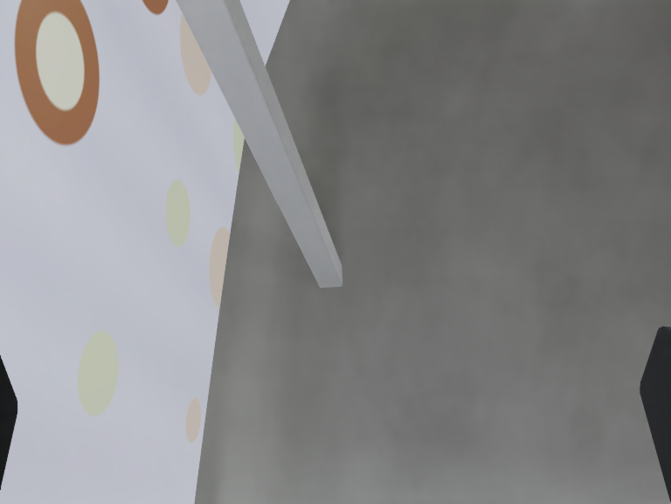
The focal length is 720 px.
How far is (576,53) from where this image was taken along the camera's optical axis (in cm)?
100.8

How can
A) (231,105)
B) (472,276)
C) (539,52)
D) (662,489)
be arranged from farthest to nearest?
1. (539,52)
2. (472,276)
3. (662,489)
4. (231,105)

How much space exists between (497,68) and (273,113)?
55.1cm

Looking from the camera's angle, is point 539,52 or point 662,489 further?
point 539,52

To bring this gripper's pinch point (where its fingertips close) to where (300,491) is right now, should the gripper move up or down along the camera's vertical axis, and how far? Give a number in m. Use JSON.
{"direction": "down", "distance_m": 0.262}

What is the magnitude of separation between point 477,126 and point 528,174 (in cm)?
10.0

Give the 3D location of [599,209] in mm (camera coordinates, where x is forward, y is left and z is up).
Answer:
(916, -338, 54)

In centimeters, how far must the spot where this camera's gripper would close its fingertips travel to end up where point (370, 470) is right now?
76.4

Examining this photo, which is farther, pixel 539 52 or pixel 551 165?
pixel 539 52

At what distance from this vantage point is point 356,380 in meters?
0.879

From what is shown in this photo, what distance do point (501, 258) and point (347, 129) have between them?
28.6 centimetres

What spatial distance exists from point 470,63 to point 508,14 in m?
0.100

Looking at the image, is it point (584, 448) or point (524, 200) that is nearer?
point (584, 448)

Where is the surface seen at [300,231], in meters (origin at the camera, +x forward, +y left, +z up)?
(0.763, 0.038, 0.022)

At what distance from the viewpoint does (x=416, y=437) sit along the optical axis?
2.767ft

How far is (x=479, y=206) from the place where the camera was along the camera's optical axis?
94.2 centimetres

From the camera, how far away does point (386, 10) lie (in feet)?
3.558

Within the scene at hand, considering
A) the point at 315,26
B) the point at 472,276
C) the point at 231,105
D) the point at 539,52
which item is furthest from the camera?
the point at 315,26

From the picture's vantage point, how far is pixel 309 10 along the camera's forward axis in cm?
110.7

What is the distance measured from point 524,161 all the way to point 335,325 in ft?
1.095

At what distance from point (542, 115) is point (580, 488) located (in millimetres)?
484

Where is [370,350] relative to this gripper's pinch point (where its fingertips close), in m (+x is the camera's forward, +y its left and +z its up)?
(0.779, -0.044, -0.105)

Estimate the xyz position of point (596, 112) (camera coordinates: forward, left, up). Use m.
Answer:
(0.969, -0.353, 0.188)

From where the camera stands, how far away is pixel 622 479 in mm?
794

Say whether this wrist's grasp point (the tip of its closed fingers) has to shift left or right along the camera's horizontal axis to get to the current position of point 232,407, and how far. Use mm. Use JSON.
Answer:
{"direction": "left", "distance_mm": 127}

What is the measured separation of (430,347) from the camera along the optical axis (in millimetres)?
881

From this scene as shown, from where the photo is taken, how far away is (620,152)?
0.941 m
